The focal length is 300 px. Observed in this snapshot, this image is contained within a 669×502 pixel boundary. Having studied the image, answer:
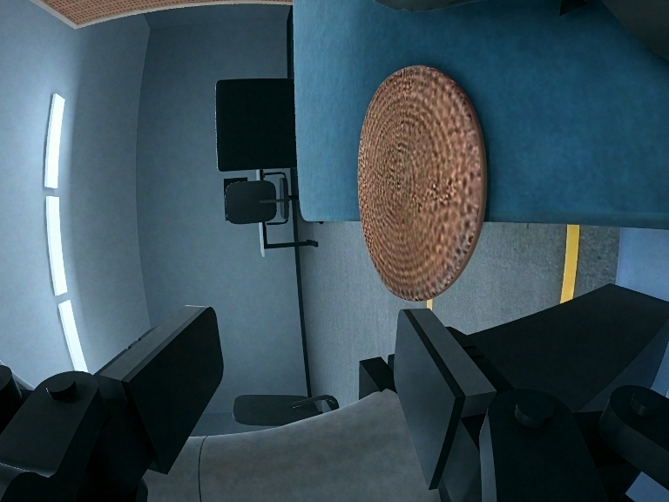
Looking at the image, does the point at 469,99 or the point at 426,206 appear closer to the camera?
the point at 469,99

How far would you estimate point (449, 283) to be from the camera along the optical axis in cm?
14.9

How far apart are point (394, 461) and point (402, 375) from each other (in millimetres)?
126

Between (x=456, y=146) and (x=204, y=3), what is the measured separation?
1.366 m

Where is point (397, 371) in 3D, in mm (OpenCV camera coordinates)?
(16, 30, 70)

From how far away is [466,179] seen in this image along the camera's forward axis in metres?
0.127

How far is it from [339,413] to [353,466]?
52 mm

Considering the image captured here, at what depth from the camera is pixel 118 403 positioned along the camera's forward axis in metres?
0.035

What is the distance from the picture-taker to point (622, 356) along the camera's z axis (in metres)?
0.178

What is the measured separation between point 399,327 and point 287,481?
0.139m

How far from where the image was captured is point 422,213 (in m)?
0.167

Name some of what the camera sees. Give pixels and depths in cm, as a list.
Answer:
- round coaster [425,183]: 16.0 cm

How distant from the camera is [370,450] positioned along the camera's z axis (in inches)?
6.09

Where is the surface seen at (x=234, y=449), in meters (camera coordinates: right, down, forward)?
(-0.064, 0.127, 0.159)

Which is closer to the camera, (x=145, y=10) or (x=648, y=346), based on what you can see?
(x=648, y=346)

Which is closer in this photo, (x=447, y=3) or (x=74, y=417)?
(x=74, y=417)

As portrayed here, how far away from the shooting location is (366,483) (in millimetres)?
138

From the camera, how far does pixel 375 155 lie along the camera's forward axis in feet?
0.721
